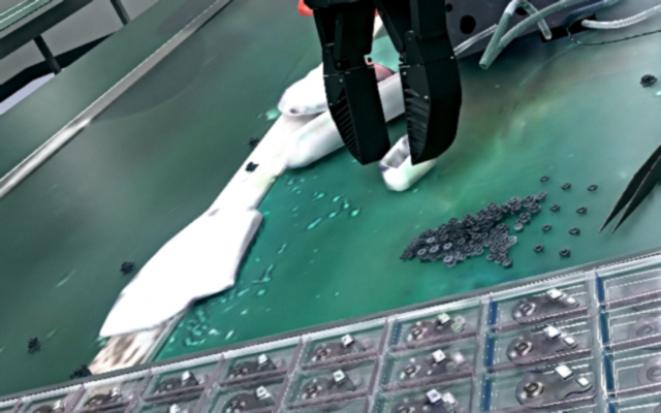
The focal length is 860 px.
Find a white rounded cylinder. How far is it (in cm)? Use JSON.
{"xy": [319, 128], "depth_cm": 66.5}
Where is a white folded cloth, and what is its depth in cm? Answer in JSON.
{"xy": [184, 277], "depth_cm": 56.8}
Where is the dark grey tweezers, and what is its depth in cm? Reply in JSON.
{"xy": [641, 191], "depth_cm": 42.3}
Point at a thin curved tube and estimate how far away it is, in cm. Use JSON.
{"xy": [536, 17], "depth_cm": 57.9}
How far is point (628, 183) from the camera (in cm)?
44.8
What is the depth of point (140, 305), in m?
0.561
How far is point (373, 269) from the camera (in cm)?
48.5
